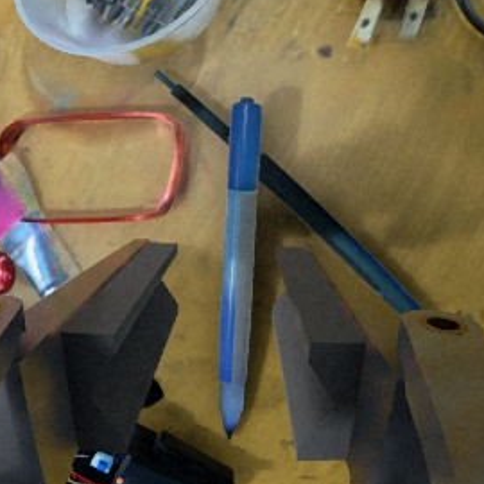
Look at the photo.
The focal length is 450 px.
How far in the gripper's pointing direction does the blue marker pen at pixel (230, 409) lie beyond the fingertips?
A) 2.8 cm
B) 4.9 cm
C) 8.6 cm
A
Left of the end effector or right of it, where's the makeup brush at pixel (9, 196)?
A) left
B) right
A
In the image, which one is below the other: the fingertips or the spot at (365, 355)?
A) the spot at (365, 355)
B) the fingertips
A
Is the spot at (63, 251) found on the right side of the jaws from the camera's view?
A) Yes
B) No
B
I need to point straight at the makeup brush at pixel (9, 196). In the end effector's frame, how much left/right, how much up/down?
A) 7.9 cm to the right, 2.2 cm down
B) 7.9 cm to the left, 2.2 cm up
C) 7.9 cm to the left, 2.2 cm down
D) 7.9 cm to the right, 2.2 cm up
B
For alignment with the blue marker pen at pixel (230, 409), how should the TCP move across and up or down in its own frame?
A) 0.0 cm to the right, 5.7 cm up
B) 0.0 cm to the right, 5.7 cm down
B
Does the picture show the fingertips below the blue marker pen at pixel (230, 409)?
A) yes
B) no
B
